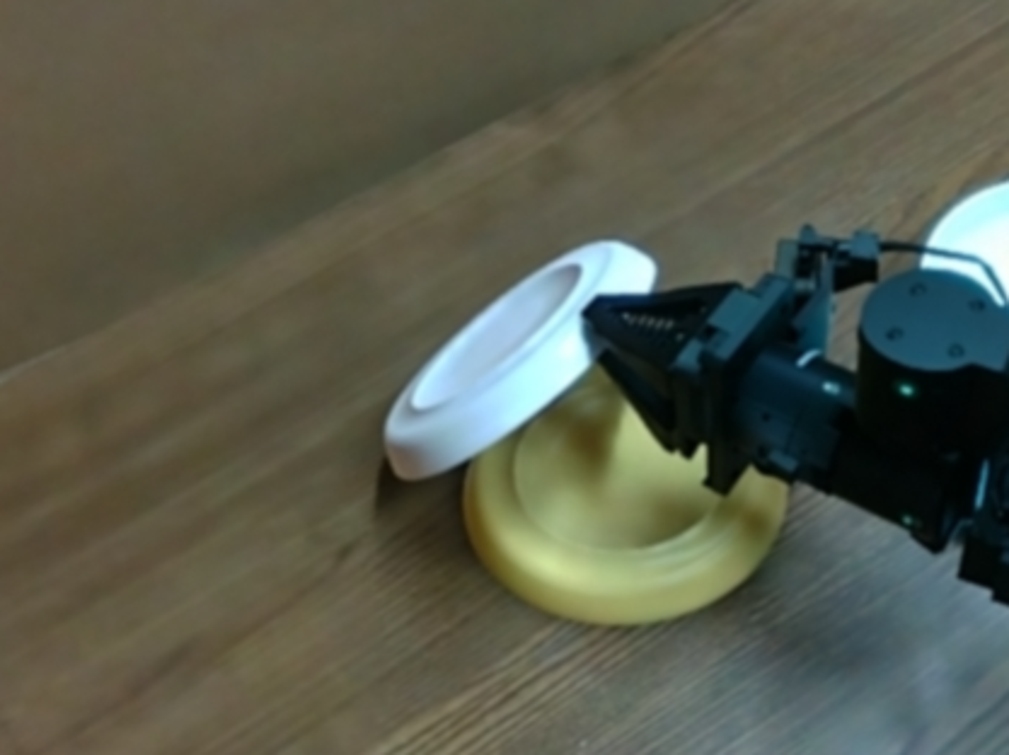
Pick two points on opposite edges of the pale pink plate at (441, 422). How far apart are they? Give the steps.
Physical span ≈ 17.3 cm
Opposite edges: (390, 461), (639, 254)
Span in pixels = √((639 - 390)² + (461 - 254)²) = 324 px
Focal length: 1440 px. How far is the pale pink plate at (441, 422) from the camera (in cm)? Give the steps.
Depth = focal length · physical span / span in pixels = 1440 · 17.3 / 324 = 76.9 cm
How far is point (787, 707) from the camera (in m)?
0.725
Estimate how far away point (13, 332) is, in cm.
97.0
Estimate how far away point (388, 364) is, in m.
0.895
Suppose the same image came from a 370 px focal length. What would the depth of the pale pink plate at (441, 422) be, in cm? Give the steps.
Depth = focal length · physical span / span in pixels = 370 · 17.3 / 324 = 19.8 cm
